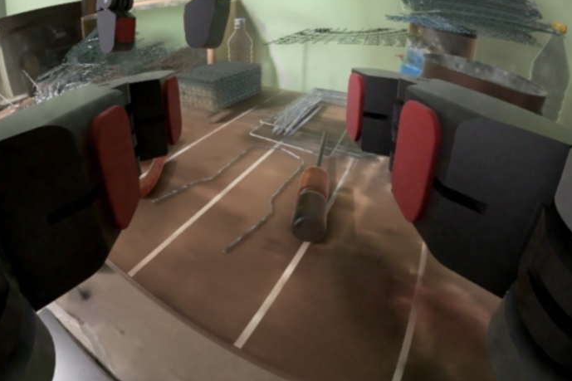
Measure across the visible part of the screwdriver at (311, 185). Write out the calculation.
Actual size ~ 2.6 cm
Edges: (299, 185), (328, 187)
Size in pixels = sqrt((328 - 299)**2 + (187 - 185)**2) = 29 px
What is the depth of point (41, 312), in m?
0.278
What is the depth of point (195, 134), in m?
0.381
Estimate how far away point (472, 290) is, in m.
0.157
